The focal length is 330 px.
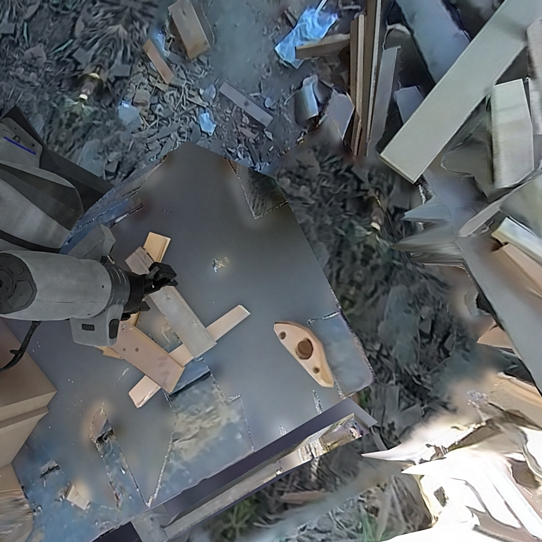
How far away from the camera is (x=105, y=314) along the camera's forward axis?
19.27 inches

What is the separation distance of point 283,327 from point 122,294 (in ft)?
0.889

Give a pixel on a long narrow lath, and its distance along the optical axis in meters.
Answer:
(239, 313), 0.686 meters

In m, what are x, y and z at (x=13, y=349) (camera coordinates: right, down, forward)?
(-0.605, 0.183, 0.769)

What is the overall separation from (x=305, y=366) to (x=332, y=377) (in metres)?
0.075

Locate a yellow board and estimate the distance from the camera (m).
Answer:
[155,245], 0.743 m

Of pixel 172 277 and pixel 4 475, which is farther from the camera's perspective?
pixel 4 475

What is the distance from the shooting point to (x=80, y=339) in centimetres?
50.6

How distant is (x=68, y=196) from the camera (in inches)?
17.39

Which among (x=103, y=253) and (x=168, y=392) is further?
(x=168, y=392)

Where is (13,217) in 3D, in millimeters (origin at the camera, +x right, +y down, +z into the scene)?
(-322, -66, 410)

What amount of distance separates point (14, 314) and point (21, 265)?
5.7cm

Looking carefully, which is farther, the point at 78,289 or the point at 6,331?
the point at 6,331

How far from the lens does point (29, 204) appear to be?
0.413 meters

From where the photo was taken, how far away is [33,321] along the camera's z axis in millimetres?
567

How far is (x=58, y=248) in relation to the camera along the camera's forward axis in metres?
0.465

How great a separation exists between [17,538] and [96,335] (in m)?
0.584

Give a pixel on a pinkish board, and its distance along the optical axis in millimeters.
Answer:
[127,341], 716 millimeters

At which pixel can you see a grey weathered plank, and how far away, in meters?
(168, 306), 0.697 meters

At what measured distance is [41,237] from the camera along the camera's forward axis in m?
0.432

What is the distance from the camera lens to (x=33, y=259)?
0.376 meters
